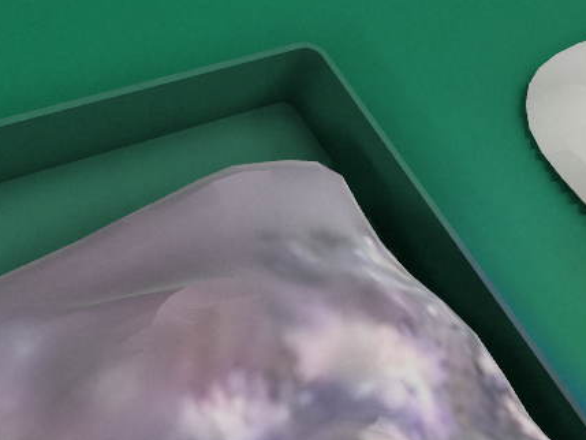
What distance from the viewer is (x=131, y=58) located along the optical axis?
357 mm

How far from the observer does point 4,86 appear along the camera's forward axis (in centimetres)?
33.3

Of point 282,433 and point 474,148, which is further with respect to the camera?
point 474,148

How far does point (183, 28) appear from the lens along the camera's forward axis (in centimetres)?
37.3

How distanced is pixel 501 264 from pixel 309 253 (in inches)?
4.33

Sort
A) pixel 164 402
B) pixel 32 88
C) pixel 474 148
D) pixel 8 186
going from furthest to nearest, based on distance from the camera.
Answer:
pixel 474 148, pixel 32 88, pixel 8 186, pixel 164 402

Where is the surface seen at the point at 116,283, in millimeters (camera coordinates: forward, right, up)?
(249, -44, -16)

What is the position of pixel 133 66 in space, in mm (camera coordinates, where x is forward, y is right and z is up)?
(355, -57, 54)

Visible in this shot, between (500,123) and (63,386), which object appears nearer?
(63,386)

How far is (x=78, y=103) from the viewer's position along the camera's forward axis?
11.74 inches

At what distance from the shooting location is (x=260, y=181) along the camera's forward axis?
11.16 inches

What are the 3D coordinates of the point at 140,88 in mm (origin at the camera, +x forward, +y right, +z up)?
(309, -47, 41)

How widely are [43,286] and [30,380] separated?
0.110 ft

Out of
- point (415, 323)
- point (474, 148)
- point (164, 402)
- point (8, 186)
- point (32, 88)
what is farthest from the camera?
point (474, 148)

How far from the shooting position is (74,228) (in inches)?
12.06

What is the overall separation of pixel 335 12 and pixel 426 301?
174 mm

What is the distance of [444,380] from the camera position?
24.9cm

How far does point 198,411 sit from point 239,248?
0.180 feet

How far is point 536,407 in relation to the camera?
0.994 feet

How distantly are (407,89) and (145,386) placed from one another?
211mm

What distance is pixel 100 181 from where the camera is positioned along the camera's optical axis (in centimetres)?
31.9

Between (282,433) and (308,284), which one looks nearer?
(282,433)

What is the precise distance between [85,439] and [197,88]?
0.473ft
